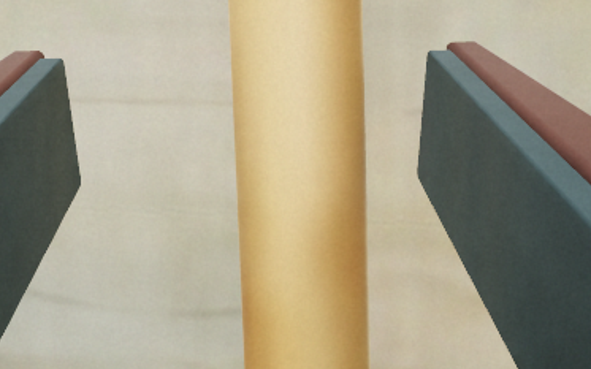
Operator: The surface at 556,163 is how far from the camera (cm)?
Robot: About 6.4 centimetres
Operator: The wooden slatted shelf rack at 298,7 is how far from the camera (cm)?
Robot: About 8.7 centimetres
Operator: The surface at 257,70 is how far from the camera (cm)?
Robot: About 8.9 centimetres
Operator: The surface at 482,285 is how far from the camera (cm)?
Robot: About 7.9 centimetres
